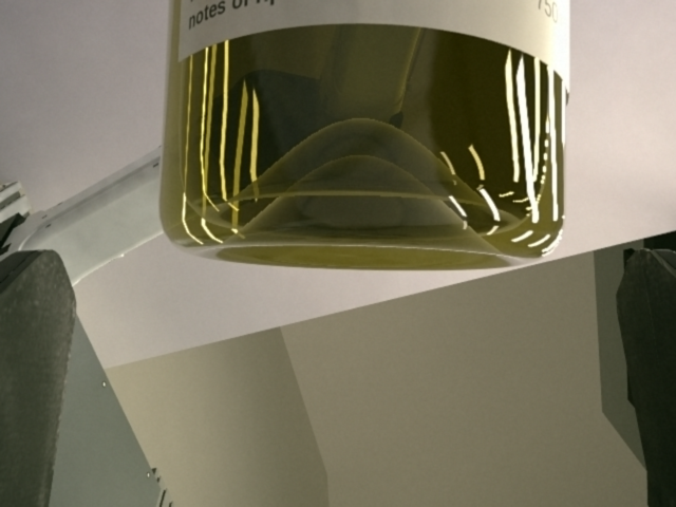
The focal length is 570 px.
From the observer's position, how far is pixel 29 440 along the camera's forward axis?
80 mm

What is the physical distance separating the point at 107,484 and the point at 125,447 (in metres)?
0.081

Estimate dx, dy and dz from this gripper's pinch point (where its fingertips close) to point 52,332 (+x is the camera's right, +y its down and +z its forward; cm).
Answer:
(-4.5, -0.2, -1.1)

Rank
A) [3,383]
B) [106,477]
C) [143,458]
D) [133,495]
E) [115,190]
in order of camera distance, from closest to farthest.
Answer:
[3,383], [115,190], [106,477], [133,495], [143,458]

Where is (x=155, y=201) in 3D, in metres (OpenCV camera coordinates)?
(-0.137, -0.039, 0.429)

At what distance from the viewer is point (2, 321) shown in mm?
74

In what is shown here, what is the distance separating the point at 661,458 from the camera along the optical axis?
8.3cm

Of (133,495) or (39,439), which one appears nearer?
(39,439)

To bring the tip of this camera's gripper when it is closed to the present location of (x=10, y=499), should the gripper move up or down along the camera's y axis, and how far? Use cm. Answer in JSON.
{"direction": "down", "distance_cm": 1.9}

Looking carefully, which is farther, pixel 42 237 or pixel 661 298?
pixel 42 237

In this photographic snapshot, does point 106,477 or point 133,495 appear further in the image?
point 133,495

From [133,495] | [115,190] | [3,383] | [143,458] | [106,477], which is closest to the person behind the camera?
[3,383]

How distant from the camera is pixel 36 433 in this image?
0.082m

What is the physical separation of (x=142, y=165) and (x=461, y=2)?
15.36 inches

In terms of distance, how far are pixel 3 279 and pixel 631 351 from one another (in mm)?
94

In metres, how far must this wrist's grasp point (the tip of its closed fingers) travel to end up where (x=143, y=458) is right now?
0.945

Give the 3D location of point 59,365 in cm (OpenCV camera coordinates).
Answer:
(-4.3, 1.8, 8.9)

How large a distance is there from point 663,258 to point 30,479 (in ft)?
0.314

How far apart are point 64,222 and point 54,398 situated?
15.23 inches

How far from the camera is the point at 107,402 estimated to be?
2.805ft

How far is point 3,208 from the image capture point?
72.2 centimetres

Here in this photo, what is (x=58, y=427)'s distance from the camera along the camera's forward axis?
0.088 m

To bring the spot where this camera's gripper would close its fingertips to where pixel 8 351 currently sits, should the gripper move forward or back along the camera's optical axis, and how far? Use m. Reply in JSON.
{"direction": "back", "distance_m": 0.022}

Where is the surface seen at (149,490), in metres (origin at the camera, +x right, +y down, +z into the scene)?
(-0.305, 0.383, 0.923)

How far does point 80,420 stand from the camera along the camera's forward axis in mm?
772

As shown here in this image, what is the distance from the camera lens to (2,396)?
7.4cm
